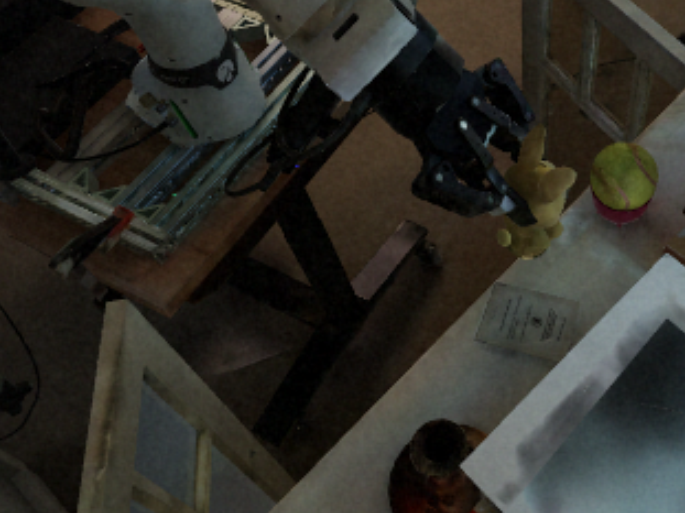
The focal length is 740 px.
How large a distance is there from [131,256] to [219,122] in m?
0.239

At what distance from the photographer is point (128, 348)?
87.4 centimetres

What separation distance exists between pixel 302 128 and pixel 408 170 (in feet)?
5.266

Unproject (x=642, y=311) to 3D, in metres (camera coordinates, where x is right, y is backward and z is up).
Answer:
(0.212, -0.498, -0.041)

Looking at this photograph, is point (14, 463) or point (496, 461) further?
point (14, 463)

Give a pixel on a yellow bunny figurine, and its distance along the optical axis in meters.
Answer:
(534, 188), 0.558 meters

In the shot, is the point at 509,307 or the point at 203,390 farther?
the point at 203,390

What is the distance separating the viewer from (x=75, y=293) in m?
2.152

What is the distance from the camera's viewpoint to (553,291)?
658 mm

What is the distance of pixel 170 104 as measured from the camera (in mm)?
1220

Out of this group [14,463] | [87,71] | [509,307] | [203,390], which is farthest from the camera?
[14,463]

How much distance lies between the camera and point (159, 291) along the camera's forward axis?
1.186 m

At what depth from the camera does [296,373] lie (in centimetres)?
172.5

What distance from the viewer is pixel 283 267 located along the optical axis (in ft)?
6.714

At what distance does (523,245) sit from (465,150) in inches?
4.58

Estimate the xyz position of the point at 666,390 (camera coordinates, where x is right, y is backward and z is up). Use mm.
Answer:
(215, -465, -92)

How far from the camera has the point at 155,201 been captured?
1.261 metres

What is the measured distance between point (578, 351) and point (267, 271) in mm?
1460
